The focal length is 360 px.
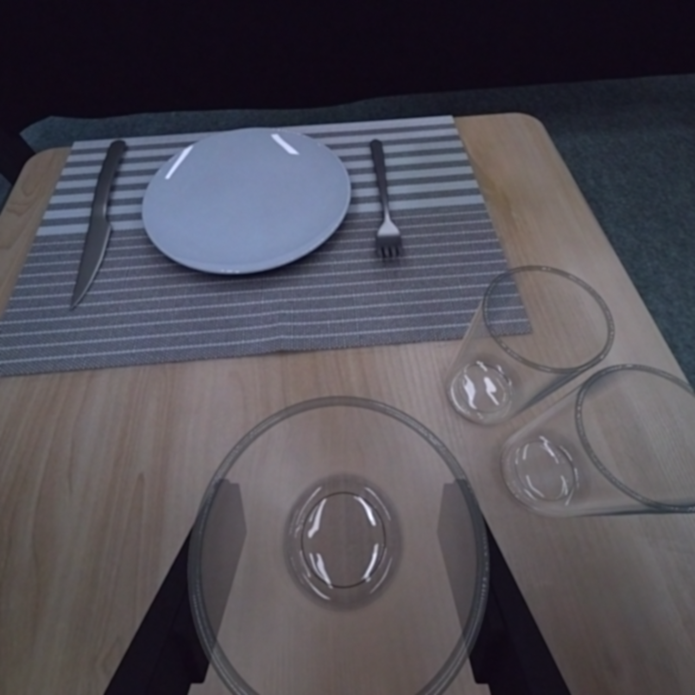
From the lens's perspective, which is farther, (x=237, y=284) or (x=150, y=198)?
(x=150, y=198)

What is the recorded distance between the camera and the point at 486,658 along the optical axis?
0.080m

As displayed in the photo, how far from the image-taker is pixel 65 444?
0.267 metres

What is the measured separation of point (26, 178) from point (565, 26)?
4.538 feet

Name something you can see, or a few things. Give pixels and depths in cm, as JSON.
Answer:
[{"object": "silver metal knife", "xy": [102, 233], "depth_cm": 35.6}, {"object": "clear glass tumbler", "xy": [621, 463], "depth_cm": 20.9}, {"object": "white round plate", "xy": [197, 195], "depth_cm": 37.1}, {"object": "silver metal fork", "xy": [389, 235], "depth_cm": 34.9}]

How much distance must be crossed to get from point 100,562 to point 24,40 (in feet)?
4.838

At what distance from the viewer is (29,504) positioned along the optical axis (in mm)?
249

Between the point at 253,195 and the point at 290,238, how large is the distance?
0.236 feet

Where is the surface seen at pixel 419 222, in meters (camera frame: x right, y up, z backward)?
(0.071, 0.124, -0.360)

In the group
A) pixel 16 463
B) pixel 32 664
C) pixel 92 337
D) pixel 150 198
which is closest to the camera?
pixel 32 664

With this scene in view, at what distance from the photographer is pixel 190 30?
3.233 ft

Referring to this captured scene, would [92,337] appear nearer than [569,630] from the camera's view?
No

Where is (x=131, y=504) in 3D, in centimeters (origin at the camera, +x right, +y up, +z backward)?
(-14.8, -10.7, -24.8)

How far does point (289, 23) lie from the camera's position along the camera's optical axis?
0.976 meters

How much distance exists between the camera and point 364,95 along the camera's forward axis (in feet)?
3.785

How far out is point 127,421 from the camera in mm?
275

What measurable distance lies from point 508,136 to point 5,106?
56.57 inches

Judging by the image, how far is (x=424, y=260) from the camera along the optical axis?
0.337 meters
